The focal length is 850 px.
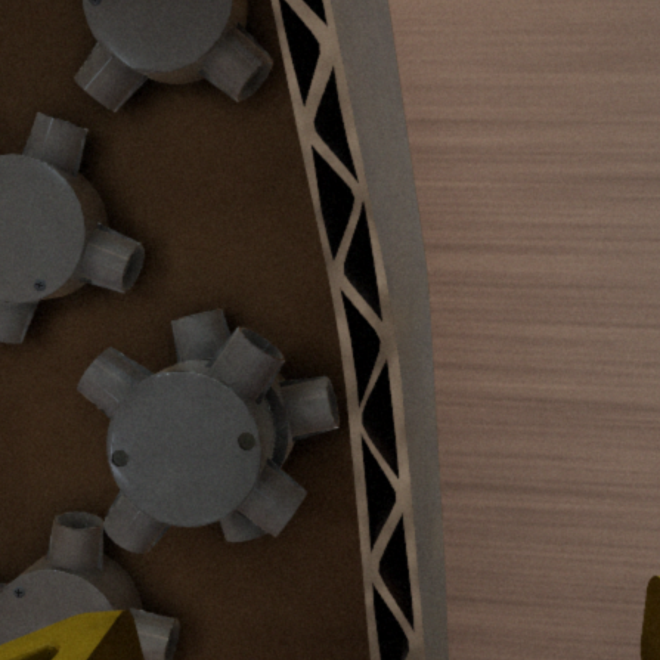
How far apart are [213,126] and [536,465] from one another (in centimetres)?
20.7

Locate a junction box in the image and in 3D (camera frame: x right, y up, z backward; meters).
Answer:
(316,394), at (-0.006, -0.027, -0.357)

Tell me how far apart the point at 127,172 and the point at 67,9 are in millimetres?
75

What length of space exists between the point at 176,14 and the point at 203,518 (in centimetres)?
20.1

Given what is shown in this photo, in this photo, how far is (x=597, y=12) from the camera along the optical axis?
355 mm

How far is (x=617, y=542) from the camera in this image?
378 mm

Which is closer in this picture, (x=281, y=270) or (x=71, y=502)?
(x=281, y=270)

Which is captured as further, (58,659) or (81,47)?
(81,47)

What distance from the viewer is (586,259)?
1.203 ft

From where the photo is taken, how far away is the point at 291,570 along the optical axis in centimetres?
39.1

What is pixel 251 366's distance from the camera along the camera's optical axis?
1.073 feet

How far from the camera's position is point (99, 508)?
0.40 metres

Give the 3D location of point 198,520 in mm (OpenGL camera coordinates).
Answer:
(-51, -74, -333)

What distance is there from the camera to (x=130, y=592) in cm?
39.3

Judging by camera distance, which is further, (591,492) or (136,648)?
(591,492)

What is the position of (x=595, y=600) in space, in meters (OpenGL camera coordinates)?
(0.119, -0.121, -0.382)

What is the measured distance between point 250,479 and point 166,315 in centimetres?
9.6

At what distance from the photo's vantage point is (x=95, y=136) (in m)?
0.38
